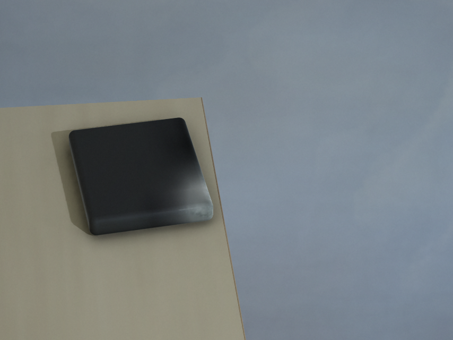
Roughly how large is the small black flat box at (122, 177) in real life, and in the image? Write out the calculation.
Actual size ≈ 8.8 cm
Endpoints: (78, 183), (200, 167)
Apparent size = √((200 − 78)² + (183 − 167)²) = 123 px
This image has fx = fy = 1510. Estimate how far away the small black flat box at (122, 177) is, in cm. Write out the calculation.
Depth = focal length × actual size / apparent size = 1510 × 8.8 / 123 = 108.0 cm
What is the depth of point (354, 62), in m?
1.59
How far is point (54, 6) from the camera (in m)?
1.50
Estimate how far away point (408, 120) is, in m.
1.65
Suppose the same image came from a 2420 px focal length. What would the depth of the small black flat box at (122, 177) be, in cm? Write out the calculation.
Depth = focal length × actual size / apparent size = 2420 × 8.8 / 123 = 173.1 cm
